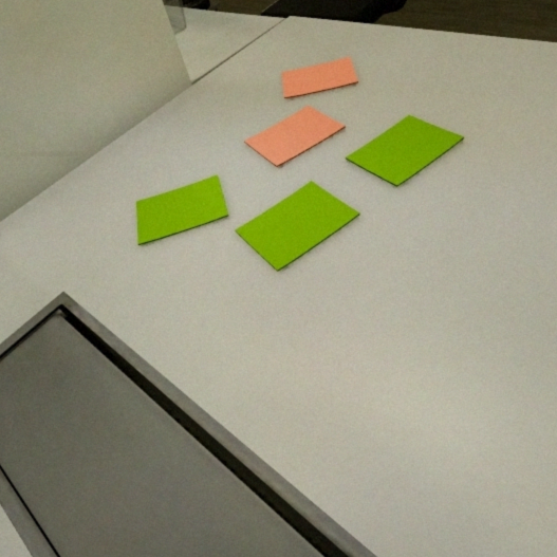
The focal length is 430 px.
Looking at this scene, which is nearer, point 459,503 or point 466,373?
point 459,503

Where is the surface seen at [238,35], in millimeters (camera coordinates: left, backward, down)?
(73, -787, -444)

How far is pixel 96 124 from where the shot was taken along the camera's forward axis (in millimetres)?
601

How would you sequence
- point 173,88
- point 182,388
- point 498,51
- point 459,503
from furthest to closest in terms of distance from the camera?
1. point 173,88
2. point 498,51
3. point 182,388
4. point 459,503

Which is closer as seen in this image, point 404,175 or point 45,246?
point 404,175

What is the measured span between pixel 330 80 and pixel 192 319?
15.88 inches

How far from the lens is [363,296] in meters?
0.365

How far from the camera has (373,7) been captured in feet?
5.061

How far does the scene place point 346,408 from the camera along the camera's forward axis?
0.308 meters

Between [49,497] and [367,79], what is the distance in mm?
580

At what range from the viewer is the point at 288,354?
0.345m

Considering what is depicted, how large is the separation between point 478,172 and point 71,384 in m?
0.425

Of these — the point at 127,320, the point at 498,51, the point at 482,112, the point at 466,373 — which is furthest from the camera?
the point at 498,51

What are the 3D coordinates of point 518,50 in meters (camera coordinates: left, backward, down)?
(-0.307, -0.555, -0.293)

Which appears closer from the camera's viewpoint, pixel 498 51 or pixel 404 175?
pixel 404 175

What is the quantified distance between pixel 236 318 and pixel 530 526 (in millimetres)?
245

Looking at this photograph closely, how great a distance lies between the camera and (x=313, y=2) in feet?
5.454

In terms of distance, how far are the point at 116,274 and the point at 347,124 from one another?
1.055 feet

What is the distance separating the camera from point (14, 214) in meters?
0.553

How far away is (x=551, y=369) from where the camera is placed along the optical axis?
0.973 feet

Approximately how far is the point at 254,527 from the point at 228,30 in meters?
0.830

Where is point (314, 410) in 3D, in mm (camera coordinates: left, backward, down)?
(-26, -312, 95)

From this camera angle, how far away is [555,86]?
0.493m
